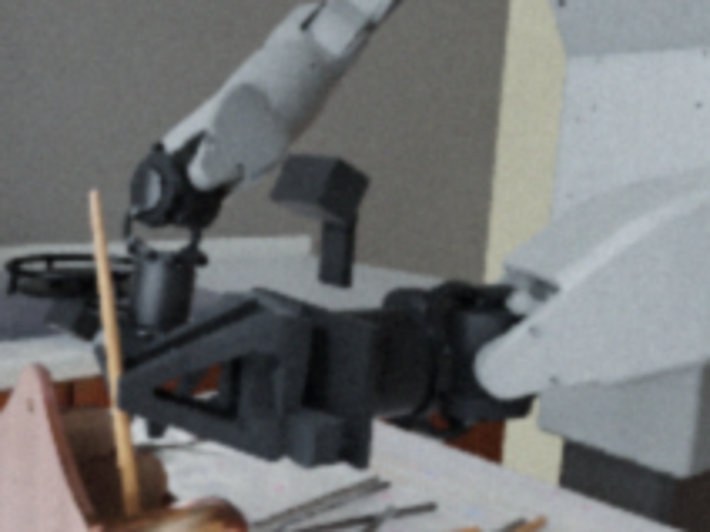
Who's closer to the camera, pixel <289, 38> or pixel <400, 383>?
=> Between pixel <289, 38> and pixel <400, 383>, the one more in the foreground is pixel <400, 383>.
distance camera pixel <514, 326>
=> In this image, the depth of pixel <514, 326> is roughly 0.438 m.
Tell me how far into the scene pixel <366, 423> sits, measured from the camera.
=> In this image, the depth of pixel <366, 423> is roughly 0.355 m.
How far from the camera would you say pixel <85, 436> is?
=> The distance between the lens and pixel <85, 436> is 0.427 m.
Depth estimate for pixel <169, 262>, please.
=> In this image, the depth of pixel <169, 262> is roughly 0.684 m.
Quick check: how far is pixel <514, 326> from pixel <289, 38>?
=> The segment joining pixel <514, 326> and pixel <289, 38> has a length of 0.633 m.
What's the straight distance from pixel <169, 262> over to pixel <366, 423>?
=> In the real scene, pixel <169, 262> and pixel <366, 423> are separated by 0.377 m, point to point.
